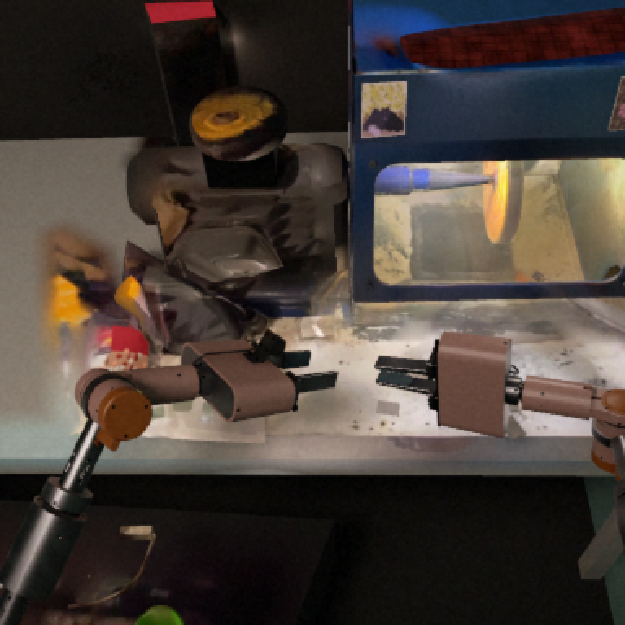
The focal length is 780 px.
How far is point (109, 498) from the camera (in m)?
1.880
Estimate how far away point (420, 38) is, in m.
0.883
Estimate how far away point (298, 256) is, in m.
1.175
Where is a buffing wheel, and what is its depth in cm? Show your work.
Location: (227, 127)
Edge pixels: (188, 123), (288, 123)
Size in pixels = 288 - 188 = 100 px
Physical size ~ 13.6 cm
Depth = focal length * physical size / size in pixels = 780 * 13.6 / 100 = 106.1 cm
